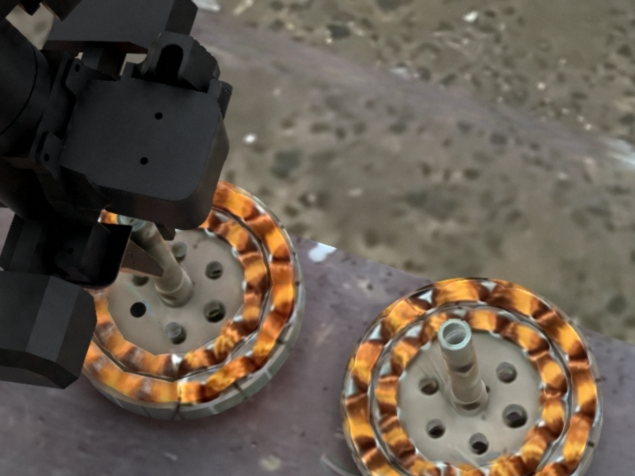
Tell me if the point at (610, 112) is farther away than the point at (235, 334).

yes

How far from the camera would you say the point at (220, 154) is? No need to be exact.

69 centimeters.

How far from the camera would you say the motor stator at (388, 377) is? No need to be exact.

82 centimeters or so.

